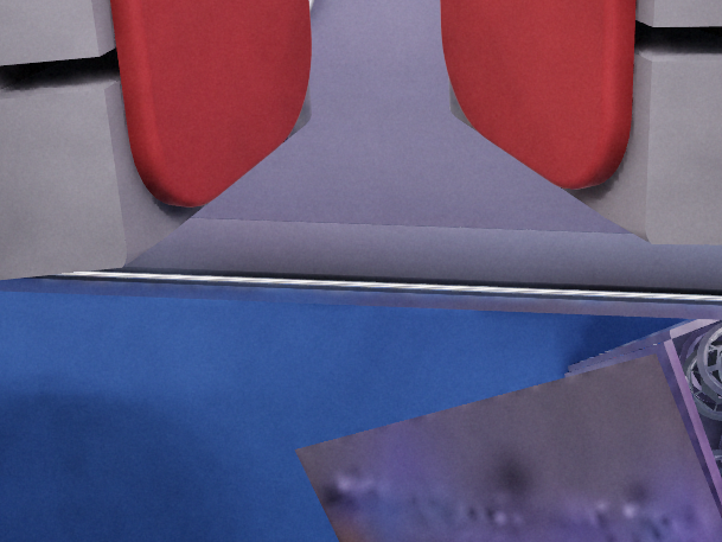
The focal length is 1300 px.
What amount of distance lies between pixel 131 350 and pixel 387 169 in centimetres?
77.7

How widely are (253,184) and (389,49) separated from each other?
33 millimetres

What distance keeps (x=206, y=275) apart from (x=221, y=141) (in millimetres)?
107

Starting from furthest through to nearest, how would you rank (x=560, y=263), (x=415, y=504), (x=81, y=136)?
1. (x=415, y=504)
2. (x=560, y=263)
3. (x=81, y=136)

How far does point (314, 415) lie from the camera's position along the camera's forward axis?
96.4 centimetres

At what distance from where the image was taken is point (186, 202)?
111mm

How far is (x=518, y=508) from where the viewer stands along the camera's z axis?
0.541m

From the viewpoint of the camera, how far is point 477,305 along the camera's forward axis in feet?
0.778

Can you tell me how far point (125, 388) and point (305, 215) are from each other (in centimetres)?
77.4

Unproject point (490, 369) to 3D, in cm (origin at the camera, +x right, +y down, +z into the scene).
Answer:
(9.5, 7.2, 96.3)

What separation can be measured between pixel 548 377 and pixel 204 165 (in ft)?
2.842

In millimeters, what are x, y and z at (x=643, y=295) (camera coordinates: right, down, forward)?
(47, 4, 217)

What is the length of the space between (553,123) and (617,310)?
12.8cm

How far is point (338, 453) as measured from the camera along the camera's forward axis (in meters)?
0.523

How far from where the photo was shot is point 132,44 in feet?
0.331

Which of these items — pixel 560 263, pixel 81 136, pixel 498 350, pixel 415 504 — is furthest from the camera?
pixel 498 350

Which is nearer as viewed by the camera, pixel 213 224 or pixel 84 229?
pixel 84 229

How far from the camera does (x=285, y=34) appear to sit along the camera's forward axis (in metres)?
0.124

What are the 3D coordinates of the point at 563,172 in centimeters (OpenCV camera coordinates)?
(1.7, -0.8, 11.2)

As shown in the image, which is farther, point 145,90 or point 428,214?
point 428,214

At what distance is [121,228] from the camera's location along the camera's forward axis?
0.350 feet

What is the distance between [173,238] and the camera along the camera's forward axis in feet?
0.724

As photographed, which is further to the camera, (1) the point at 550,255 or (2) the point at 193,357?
(2) the point at 193,357
